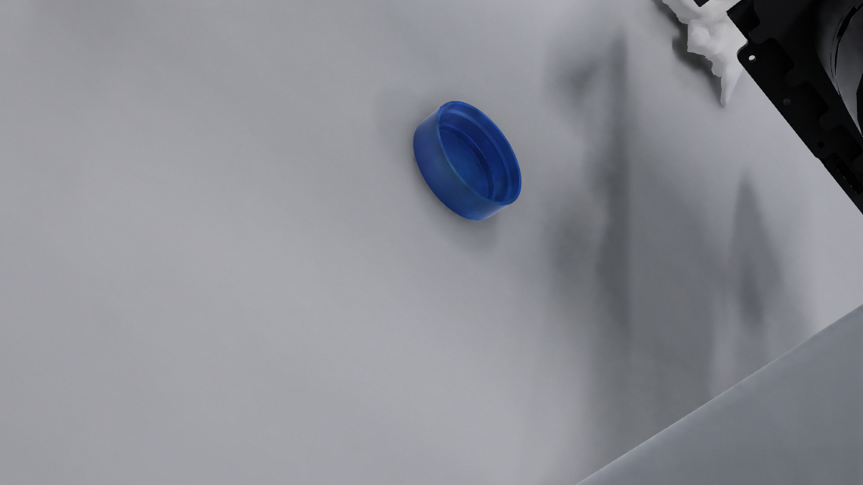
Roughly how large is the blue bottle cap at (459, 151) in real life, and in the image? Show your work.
Actual span ≈ 4.0 cm
Edge pixels: (433, 112), (499, 210)
Span in pixels = √((499 − 433)² + (210 − 112)²) = 118 px
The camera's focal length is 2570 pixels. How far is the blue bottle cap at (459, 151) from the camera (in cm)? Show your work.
Depth = focal length × actual span ÷ span in pixels = 2570 × 4.0 ÷ 118 = 87.1 cm
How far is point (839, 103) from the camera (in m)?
0.90
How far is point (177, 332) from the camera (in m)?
0.74
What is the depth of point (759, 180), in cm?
104.6
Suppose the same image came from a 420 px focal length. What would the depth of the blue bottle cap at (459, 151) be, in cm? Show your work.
Depth = focal length × actual span ÷ span in pixels = 420 × 4.0 ÷ 118 = 14.2 cm
